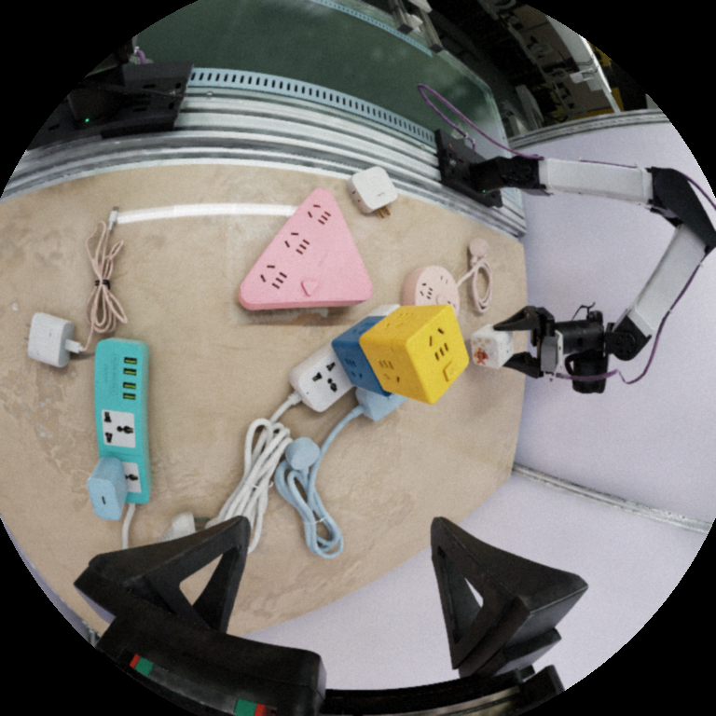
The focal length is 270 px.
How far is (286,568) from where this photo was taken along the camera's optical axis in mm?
311

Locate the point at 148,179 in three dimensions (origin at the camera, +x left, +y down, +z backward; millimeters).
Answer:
(213, -181, -172)

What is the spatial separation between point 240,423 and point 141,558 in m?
0.227

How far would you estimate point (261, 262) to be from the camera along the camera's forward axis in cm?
23.0

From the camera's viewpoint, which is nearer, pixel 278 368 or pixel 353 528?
pixel 278 368

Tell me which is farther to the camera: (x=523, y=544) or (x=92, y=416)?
(x=523, y=544)

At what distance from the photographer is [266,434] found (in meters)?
0.264

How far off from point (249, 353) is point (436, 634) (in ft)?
1.803

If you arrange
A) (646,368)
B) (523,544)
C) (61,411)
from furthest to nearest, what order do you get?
1. (523,544)
2. (646,368)
3. (61,411)

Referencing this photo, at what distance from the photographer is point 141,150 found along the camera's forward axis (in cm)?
16.7

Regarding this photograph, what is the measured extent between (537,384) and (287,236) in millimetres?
765

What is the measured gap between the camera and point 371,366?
23.9cm

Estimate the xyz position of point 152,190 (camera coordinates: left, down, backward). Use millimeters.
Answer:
(207, -168, -178)

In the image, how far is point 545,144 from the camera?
0.468 metres

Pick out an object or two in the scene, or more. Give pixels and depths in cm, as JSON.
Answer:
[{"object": "teal power strip", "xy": [130, 363], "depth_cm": 17.5}, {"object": "white charger plug", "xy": [55, 332], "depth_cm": 12.7}, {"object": "pink triangular power strip", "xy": [331, 262], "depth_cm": 25.9}, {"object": "white cube socket adapter", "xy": [490, 355], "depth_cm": 40.1}, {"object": "light blue power strip cord", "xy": [350, 416], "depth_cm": 32.2}, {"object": "yellow cube socket adapter", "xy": [405, 364], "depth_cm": 19.3}]

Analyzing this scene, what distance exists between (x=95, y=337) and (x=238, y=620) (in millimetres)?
472

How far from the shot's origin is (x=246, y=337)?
0.853 feet

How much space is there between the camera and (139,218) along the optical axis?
0.583 feet
